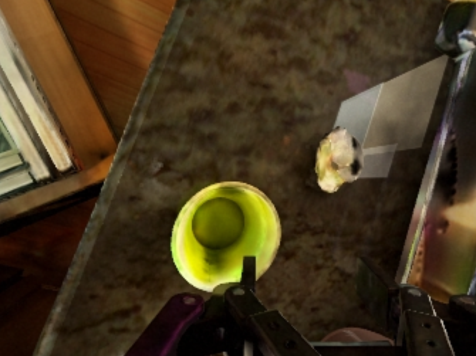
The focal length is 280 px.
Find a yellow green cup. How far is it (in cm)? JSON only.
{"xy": [228, 223], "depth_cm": 28.7}
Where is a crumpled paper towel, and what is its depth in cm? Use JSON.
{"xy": [337, 153], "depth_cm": 27.9}
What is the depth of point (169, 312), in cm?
9.7
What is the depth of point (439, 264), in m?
0.279
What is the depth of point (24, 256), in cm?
100.1
